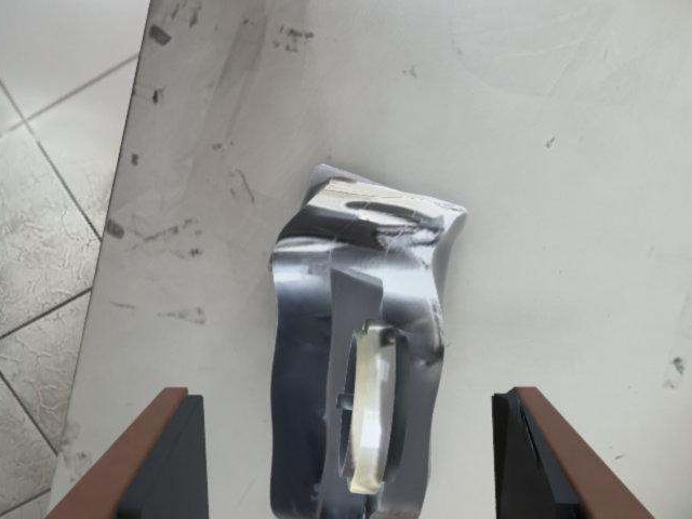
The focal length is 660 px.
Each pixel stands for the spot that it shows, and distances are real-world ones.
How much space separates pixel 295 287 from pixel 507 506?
228 millimetres

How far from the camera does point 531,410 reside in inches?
4.23

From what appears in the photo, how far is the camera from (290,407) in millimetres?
324

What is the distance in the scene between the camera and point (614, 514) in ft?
0.26

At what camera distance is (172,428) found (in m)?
0.10

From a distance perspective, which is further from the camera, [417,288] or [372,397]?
[417,288]

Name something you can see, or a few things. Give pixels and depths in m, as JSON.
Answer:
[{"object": "office supply", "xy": [367, 440], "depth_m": 0.296}]

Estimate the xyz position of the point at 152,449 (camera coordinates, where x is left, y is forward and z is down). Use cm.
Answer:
(2.8, 9.7, 2.8)

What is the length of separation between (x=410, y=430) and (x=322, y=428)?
0.142 feet

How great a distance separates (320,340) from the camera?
33.0cm

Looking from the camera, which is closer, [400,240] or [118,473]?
[118,473]

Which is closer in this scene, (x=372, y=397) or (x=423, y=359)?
(x=372, y=397)

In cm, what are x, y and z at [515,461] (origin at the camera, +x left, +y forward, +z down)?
(-2.7, 10.6, 3.3)

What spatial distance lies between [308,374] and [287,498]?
6.6 centimetres

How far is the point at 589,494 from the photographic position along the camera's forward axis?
8.3 cm

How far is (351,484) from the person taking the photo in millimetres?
317

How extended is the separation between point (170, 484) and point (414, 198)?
0.27 metres

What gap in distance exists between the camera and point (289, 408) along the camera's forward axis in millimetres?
324
